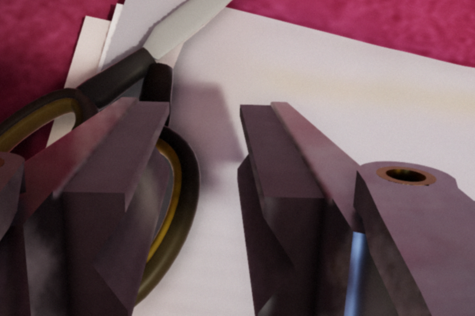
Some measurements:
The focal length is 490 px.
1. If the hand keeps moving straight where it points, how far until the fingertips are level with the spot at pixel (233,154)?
0.021 meters.
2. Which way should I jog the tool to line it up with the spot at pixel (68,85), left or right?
Left.
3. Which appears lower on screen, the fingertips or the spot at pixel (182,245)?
The spot at pixel (182,245).
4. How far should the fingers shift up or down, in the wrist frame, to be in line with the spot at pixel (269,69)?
0.013 meters up.
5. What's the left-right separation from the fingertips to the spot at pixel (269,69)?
0.020 meters right.
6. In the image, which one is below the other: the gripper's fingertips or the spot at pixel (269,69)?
The gripper's fingertips.
